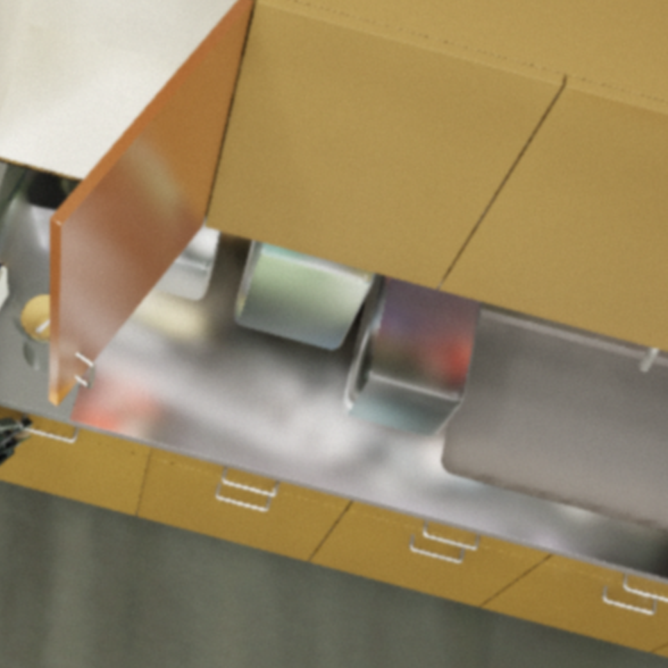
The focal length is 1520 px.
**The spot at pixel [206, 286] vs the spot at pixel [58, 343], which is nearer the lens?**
spot at pixel [58, 343]

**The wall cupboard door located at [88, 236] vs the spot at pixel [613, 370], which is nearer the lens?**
wall cupboard door located at [88, 236]

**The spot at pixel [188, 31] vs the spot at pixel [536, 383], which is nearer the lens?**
spot at pixel [188, 31]

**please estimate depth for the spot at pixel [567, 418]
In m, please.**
3.47

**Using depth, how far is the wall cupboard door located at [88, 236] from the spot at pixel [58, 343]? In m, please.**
0.31

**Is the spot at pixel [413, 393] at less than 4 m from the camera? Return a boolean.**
True

